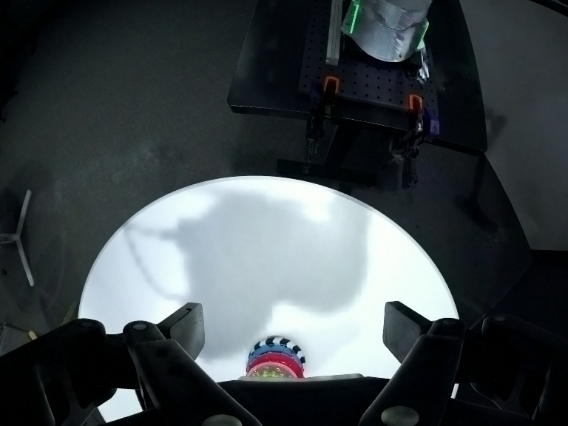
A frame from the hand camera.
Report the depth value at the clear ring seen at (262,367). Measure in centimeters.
35.3 centimeters
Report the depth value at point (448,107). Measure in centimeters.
49.4 centimeters
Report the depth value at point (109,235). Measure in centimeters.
159.5 centimeters
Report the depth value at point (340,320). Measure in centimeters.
44.8 centimeters
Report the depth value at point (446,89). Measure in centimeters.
49.8 centimeters
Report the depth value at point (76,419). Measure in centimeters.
4.2 centimeters
